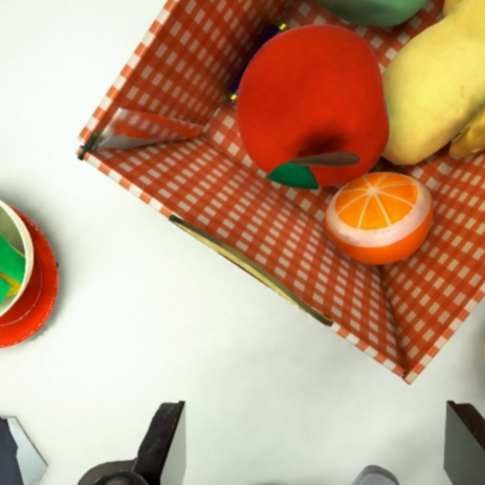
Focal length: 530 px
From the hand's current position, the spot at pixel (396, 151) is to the right.
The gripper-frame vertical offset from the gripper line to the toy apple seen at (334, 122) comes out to 9.4 centimetres up.
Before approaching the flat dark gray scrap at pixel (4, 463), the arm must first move 19.1 centimetres left and 12.7 centimetres down.
